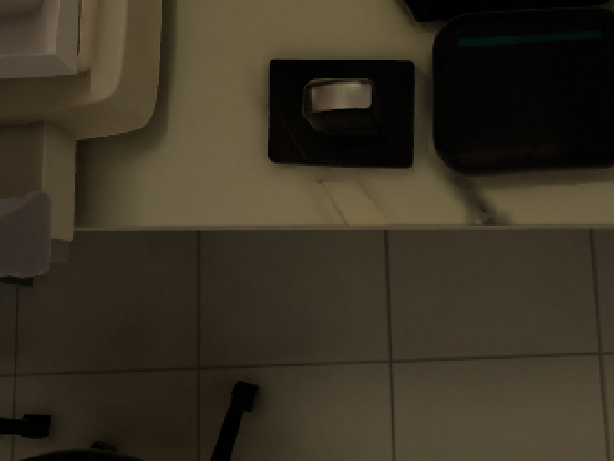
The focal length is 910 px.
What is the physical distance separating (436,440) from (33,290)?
770mm

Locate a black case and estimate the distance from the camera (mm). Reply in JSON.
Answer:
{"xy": [500, 66], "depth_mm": 714}

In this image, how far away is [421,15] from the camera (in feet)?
2.517

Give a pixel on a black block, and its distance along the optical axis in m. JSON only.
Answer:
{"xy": [358, 104], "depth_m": 0.705}

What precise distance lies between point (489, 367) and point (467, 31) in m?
0.925

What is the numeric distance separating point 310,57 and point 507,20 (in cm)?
18.2

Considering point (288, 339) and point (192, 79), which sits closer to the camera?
point (192, 79)

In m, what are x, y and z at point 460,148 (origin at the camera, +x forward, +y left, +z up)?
(0.711, -0.122, 0.065)

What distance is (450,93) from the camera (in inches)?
28.23

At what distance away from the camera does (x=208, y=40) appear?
824 mm

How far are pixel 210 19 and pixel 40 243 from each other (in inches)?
12.99

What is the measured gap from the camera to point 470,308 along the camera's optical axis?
1556 millimetres

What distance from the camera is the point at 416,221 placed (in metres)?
0.769

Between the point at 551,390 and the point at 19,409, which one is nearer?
the point at 551,390

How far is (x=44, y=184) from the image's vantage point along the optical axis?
73.5cm

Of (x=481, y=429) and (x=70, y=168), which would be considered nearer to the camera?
(x=70, y=168)

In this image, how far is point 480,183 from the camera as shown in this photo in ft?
2.503

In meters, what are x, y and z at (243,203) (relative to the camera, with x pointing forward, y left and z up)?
(0.799, 0.054, 0.024)

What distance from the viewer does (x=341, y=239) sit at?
5.292 feet
